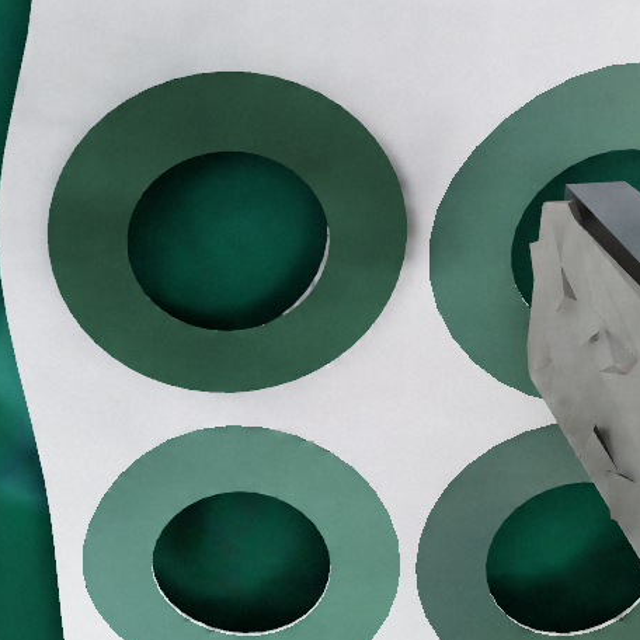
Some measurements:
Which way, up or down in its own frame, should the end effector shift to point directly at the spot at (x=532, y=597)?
Down.
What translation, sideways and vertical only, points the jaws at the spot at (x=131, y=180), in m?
Left: 0.010 meters; up: 0.005 meters.
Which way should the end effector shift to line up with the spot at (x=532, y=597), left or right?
Right.
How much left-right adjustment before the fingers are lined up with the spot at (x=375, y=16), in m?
Right: 0.011 meters.
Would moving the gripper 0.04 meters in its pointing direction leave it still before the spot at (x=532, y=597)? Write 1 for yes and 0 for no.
0
